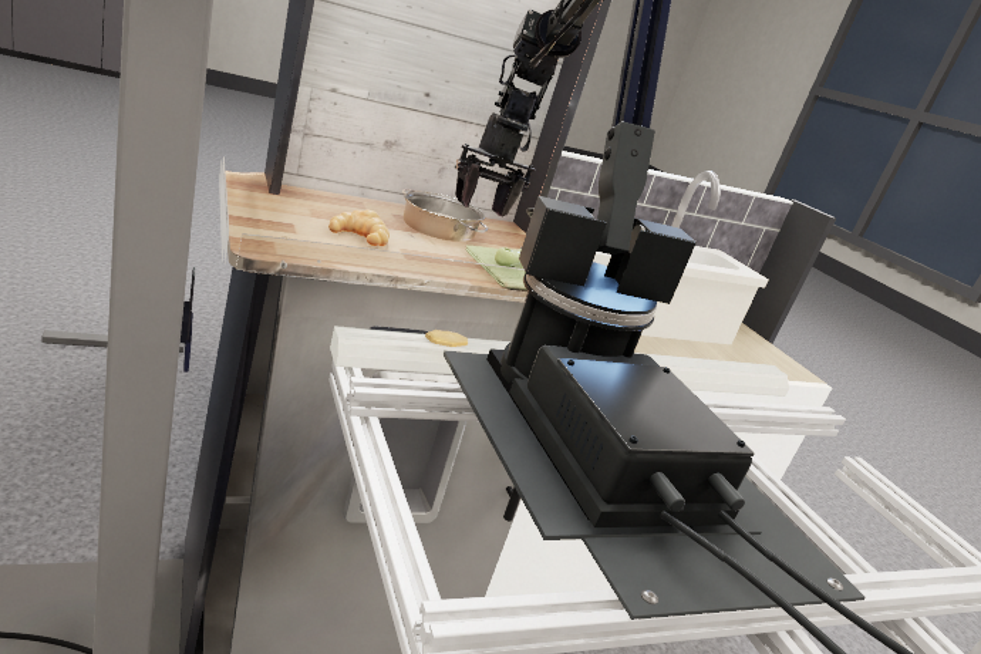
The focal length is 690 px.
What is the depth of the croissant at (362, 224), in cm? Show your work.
Real span ≈ 5.7 cm
Edges: (336, 216), (389, 233)
Apparent span = √((389 - 336)² + (233 - 216)²) = 56 px
Distance = focal length · real span / apparent span = 690 · 5.7 / 56 = 70.2 cm
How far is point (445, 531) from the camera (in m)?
0.849
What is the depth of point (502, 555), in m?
0.970
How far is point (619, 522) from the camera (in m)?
0.380
